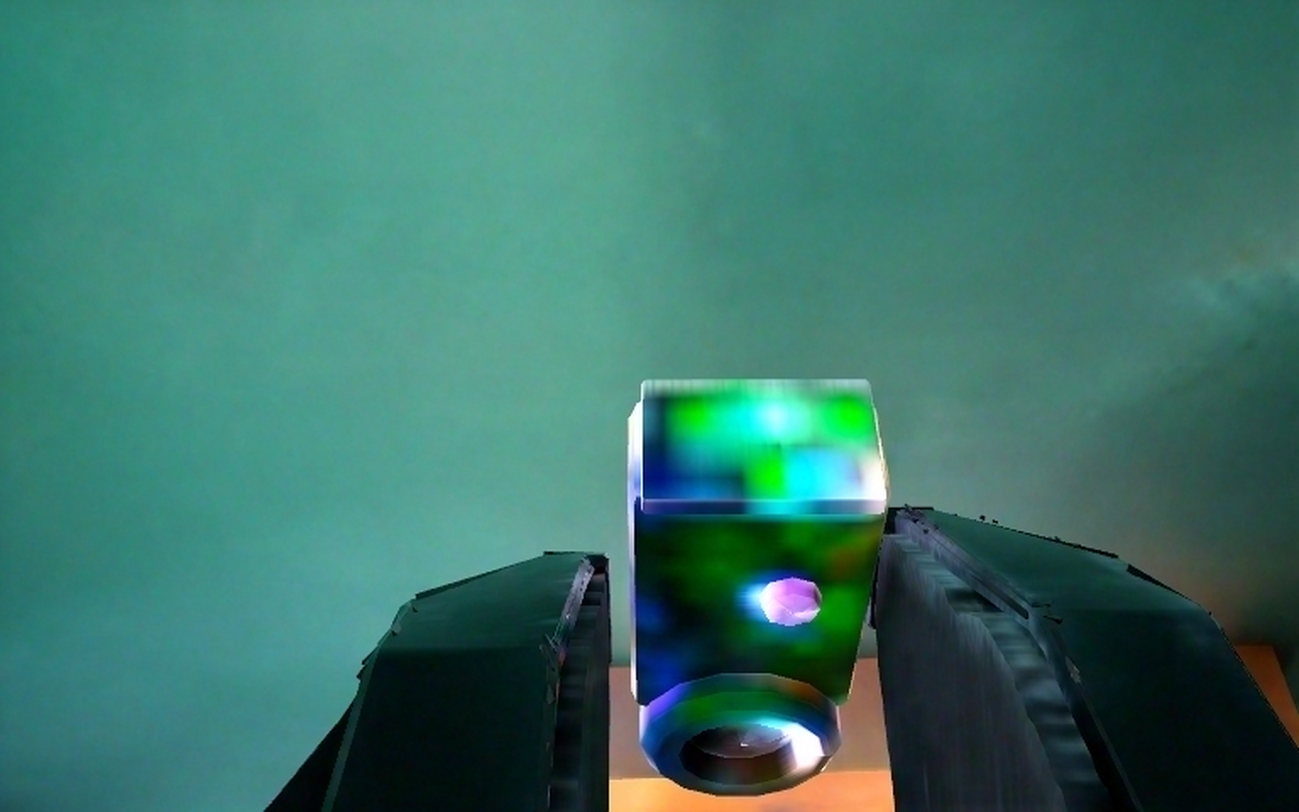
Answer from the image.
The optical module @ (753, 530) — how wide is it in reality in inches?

Around 0.5 inches

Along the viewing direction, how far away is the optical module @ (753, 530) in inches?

Around 2.7 inches

